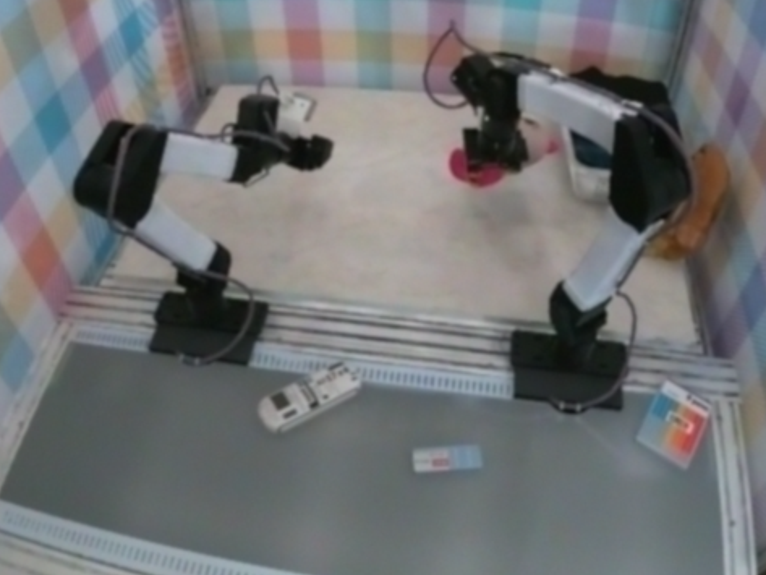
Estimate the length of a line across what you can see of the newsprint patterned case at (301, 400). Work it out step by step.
Real size ≈ 16.6 cm
Endpoints: (261, 421), (357, 373)
Apparent size = √((357 − 261)² + (421 − 373)²) = 107 px
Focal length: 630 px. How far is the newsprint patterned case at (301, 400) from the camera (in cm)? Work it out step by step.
Distance = focal length × real size ÷ apparent size = 630 × 16.6 ÷ 107 = 97.7 cm
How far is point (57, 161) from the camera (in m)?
1.064
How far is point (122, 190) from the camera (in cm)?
71.8
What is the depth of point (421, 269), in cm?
113.1
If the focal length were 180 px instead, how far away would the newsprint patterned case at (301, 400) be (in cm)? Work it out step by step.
Distance = focal length × real size ÷ apparent size = 180 × 16.6 ÷ 107 = 27.9 cm
